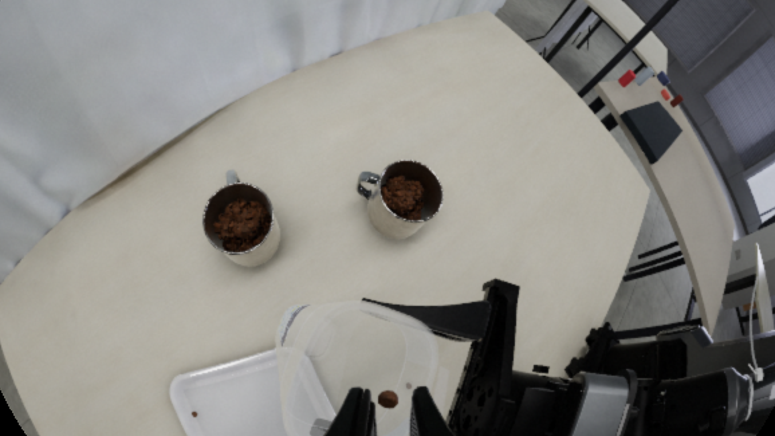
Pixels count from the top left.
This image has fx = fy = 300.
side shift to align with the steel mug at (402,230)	right by 14 mm
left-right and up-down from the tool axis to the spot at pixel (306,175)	left by 120 mm / up by 73 mm
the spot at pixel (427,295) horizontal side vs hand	right
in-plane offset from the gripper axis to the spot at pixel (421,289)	right by 40 mm / down by 78 mm
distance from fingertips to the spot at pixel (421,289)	301 mm
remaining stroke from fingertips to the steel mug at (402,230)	276 mm
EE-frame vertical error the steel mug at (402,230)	up by 7 mm
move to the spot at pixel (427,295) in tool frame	right by 48 mm / down by 87 mm / forward by 284 mm
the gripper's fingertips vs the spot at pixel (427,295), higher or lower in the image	lower
